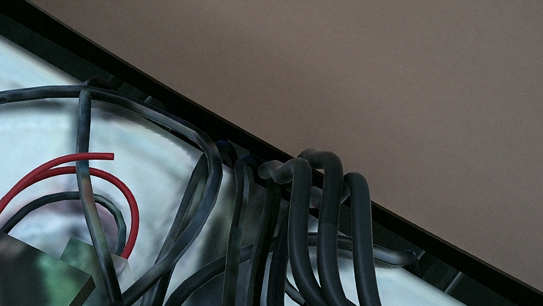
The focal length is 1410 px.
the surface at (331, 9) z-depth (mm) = 494
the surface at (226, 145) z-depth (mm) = 476
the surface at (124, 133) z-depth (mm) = 486
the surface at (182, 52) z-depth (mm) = 487
